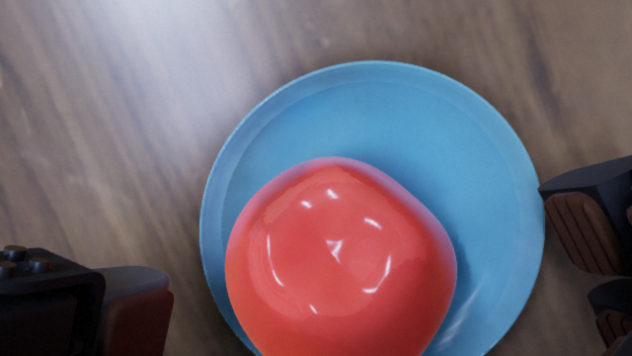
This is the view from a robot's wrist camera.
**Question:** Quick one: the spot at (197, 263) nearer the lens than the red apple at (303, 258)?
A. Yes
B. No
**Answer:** B

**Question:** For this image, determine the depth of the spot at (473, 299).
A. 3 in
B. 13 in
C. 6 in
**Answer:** C

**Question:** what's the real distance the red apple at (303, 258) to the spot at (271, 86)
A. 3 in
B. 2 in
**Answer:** A

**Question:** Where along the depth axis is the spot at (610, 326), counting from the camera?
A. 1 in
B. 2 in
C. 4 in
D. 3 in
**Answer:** C

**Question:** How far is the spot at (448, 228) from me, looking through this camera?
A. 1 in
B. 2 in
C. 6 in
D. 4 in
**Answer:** C

